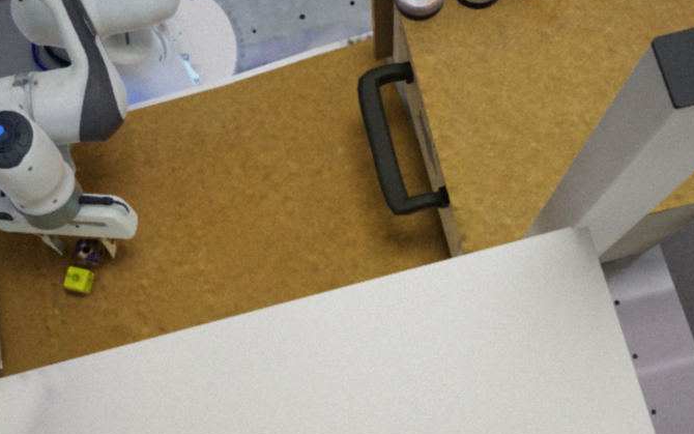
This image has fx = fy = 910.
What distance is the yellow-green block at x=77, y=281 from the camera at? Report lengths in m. approx. 1.39m
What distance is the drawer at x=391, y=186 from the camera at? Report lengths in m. approx. 1.27m
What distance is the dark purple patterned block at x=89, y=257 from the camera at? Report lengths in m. approx. 1.39m
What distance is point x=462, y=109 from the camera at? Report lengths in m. approx. 1.22m
